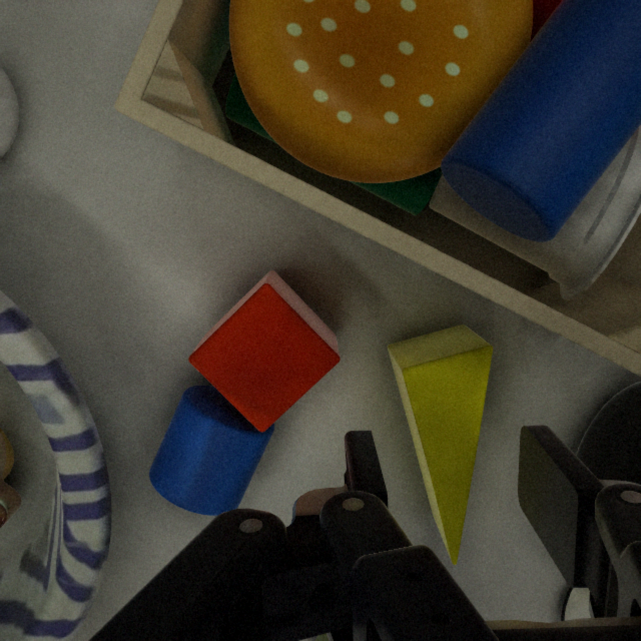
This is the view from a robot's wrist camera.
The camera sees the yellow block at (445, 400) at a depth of 0.173 m.
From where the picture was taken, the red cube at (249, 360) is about 0.170 m away.
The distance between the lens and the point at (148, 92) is 0.126 m.
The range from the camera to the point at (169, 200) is 0.192 m.
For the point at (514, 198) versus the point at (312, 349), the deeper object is the point at (312, 349).
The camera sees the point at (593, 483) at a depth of 0.129 m.
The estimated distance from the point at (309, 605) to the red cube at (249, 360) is 0.072 m.
